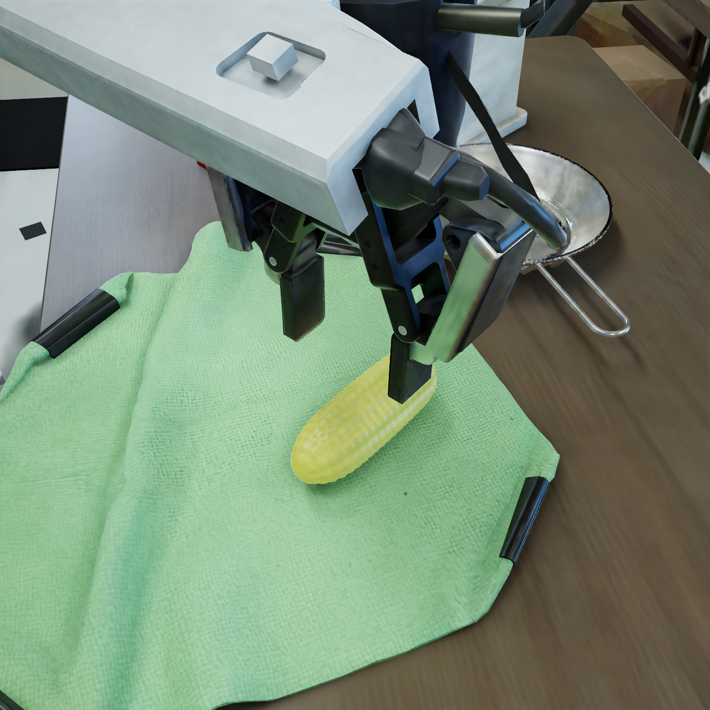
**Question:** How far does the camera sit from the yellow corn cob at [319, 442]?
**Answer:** 37.5 centimeters

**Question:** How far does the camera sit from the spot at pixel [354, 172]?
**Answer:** 18.7 centimeters

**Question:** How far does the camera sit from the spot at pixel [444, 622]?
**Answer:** 34.2 centimeters

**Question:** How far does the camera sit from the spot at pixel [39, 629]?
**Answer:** 34.3 centimeters

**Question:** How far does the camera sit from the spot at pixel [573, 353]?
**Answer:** 46.2 centimeters

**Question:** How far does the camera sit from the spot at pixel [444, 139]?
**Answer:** 27.6 centimeters

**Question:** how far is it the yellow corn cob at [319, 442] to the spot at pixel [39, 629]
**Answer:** 13.6 centimeters

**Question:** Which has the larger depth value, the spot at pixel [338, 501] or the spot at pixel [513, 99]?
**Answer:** the spot at pixel [513, 99]

